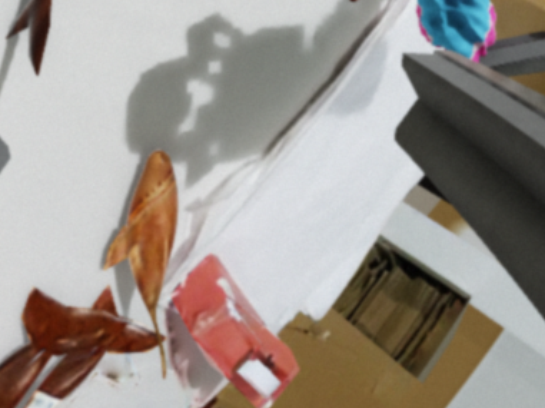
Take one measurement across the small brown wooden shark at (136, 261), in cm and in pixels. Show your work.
Actual size ≈ 5.1 cm
Endpoints: (105, 259), (168, 264)
Apparent size = √((168 − 105)² + (264 − 259)²) = 63 px
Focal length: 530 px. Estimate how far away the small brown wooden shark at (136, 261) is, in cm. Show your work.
Depth = focal length × actual size ÷ apparent size = 530 × 5.1 ÷ 63 = 42.9 cm
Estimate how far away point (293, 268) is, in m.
0.671
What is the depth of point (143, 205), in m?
0.397
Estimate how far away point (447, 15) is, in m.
0.199
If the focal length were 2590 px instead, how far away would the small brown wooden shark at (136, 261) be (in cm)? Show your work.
Depth = focal length × actual size ÷ apparent size = 2590 × 5.1 ÷ 63 = 209.7 cm
